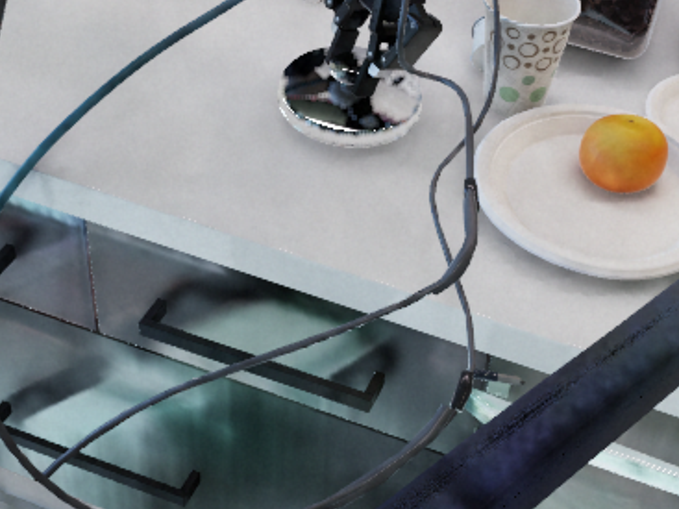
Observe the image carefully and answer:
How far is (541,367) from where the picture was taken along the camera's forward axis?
941 millimetres

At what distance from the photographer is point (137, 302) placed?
110.8 cm

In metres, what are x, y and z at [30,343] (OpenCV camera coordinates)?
(-0.296, 0.084, 1.218)

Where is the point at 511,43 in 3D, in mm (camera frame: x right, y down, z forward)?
(151, -185, 1047)

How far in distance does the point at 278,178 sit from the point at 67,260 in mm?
212

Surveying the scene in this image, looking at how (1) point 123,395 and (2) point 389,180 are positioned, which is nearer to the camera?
(2) point 389,180

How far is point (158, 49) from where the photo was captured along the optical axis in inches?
40.60

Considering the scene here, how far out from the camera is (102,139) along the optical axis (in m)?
1.065

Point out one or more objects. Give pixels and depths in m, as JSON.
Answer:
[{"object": "orange", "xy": [615, 145], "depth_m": 1.010}]

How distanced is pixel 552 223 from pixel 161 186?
12.87 inches

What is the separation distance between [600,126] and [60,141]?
0.464 meters

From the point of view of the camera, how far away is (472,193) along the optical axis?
770mm

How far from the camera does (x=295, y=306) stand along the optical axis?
102.5 cm

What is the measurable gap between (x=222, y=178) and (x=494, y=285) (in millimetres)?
251

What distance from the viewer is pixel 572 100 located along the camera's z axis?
3.730ft

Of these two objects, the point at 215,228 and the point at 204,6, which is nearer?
the point at 215,228

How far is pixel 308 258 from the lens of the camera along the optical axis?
3.183 feet
